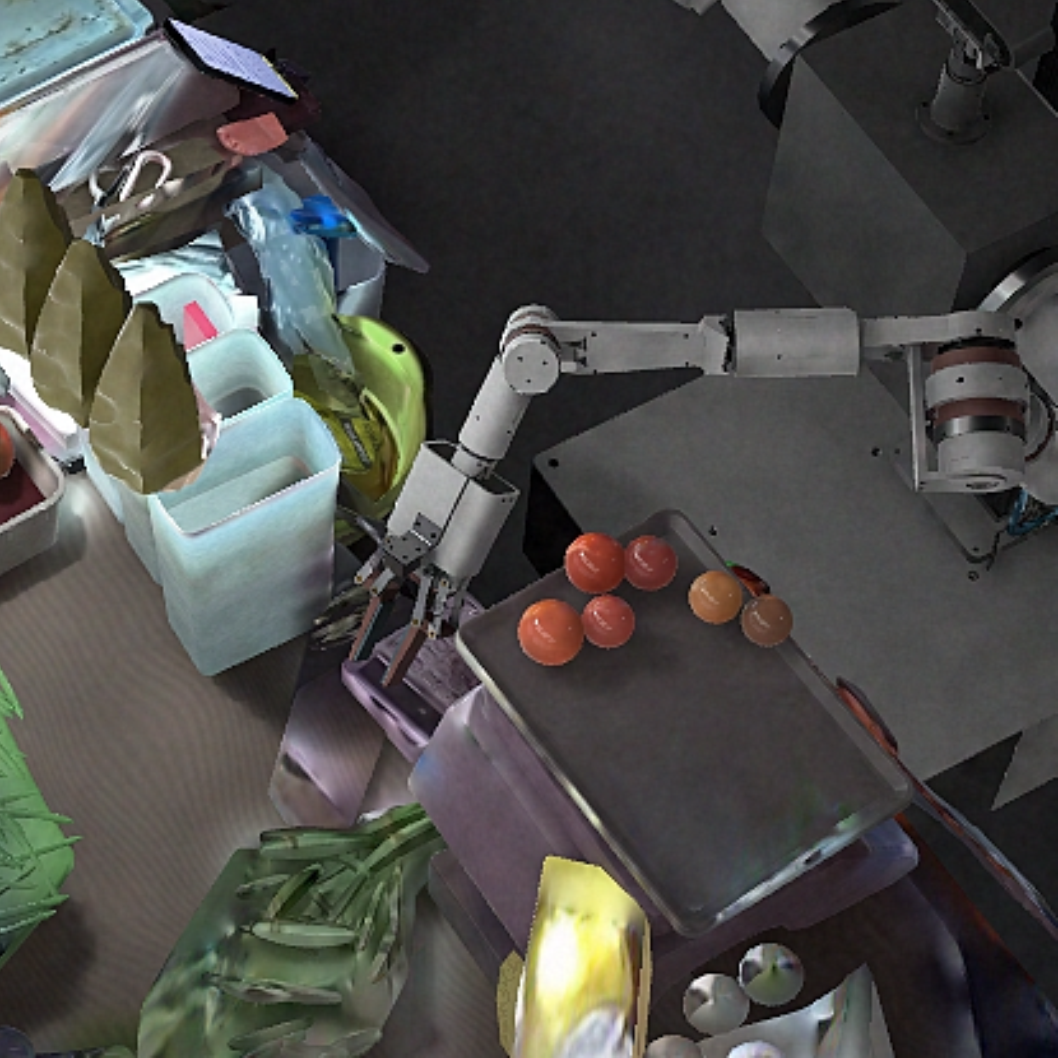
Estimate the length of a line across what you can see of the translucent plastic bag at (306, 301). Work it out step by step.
Real span ≈ 18.0 cm
Endpoints: (257, 191), (334, 364)
Apparent span = √((334 - 257)² + (364 - 191)²) = 189 px
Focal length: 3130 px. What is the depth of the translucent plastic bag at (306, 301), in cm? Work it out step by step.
Depth = focal length × real span / apparent span = 3130 × 18.0 / 189 = 298.1 cm
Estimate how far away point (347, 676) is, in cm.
274.2
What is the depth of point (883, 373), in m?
3.00
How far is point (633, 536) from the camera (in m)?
2.54
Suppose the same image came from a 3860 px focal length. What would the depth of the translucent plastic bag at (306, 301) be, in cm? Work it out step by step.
Depth = focal length × real span / apparent span = 3860 × 18.0 / 189 = 367.6 cm
